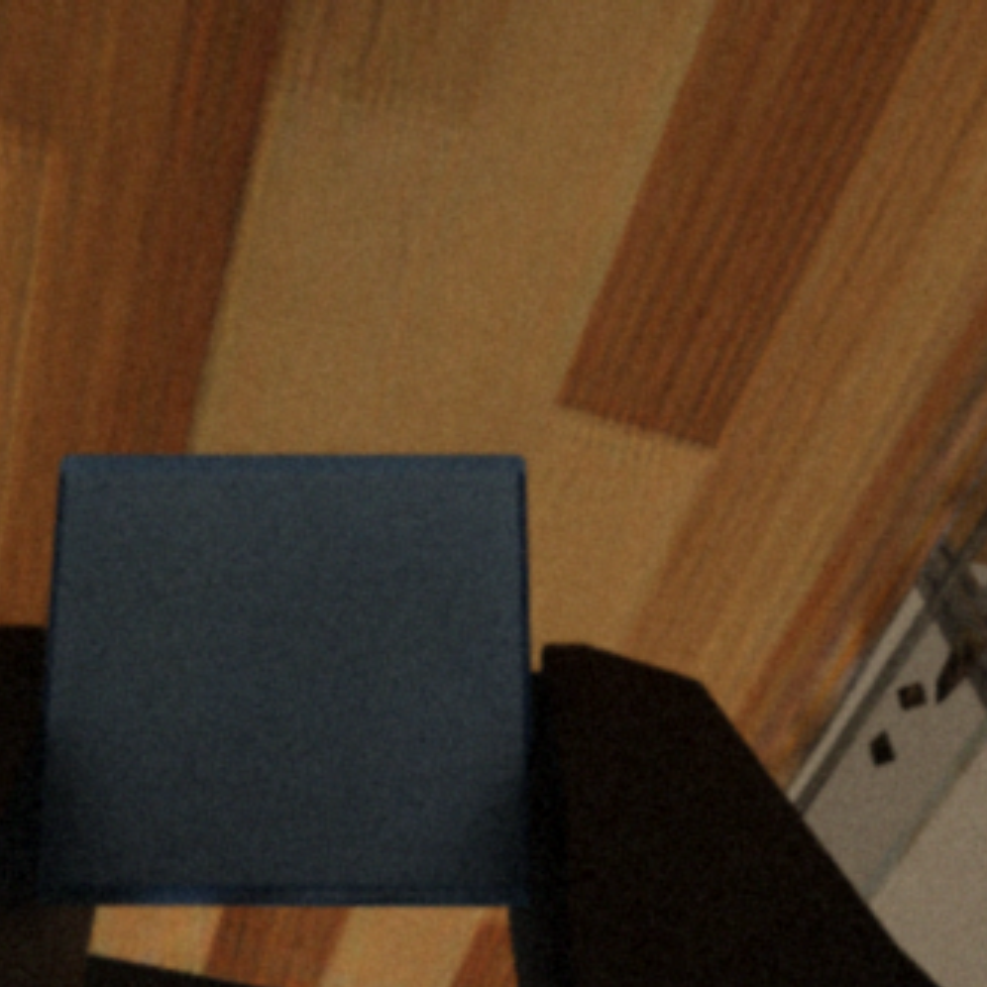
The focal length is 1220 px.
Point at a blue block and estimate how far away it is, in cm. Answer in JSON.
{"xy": [384, 604], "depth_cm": 7.4}
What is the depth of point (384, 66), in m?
0.182
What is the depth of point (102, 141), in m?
0.188
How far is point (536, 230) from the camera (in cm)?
19.5
